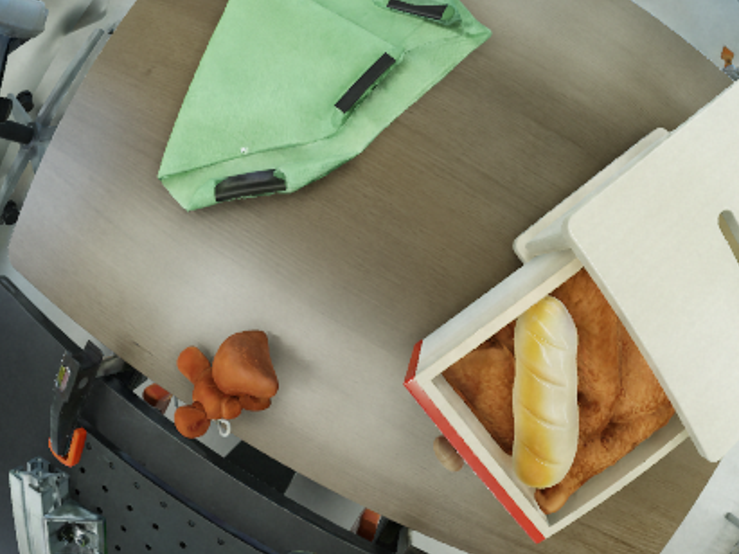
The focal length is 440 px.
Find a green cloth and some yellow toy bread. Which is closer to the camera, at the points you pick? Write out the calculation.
Green cloth: at (290, 116), depth ≈ 25.3 cm
Yellow toy bread: at (543, 364), depth ≈ 19.0 cm
Comparison: 19.0 < 25.3
Closer: yellow toy bread
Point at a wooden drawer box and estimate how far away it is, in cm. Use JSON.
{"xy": [709, 268], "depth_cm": 17.5}
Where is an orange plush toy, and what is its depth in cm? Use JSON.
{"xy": [252, 389], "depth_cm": 23.6}
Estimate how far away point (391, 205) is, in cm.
27.2
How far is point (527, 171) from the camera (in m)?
0.275
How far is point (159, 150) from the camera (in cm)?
25.8
